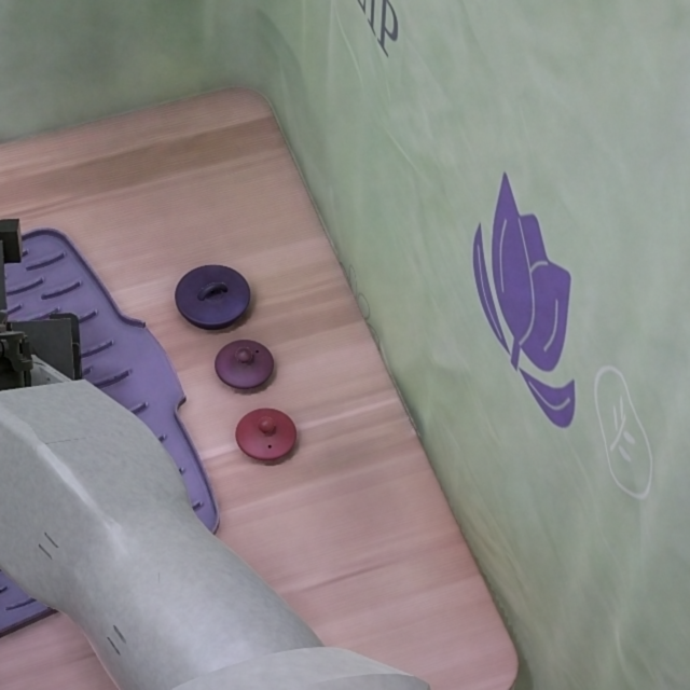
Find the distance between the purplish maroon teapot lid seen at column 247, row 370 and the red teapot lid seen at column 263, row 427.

6.1 cm

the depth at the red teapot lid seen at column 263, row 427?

128.6 cm

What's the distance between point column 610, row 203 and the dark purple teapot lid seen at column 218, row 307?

55.1 cm

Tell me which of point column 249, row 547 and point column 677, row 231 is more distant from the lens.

point column 249, row 547

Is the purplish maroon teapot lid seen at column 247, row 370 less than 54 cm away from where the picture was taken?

no

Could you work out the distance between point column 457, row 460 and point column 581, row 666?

18.8 cm

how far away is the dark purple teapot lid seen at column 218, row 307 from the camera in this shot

136.0 cm

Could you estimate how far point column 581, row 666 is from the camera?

111.5 cm

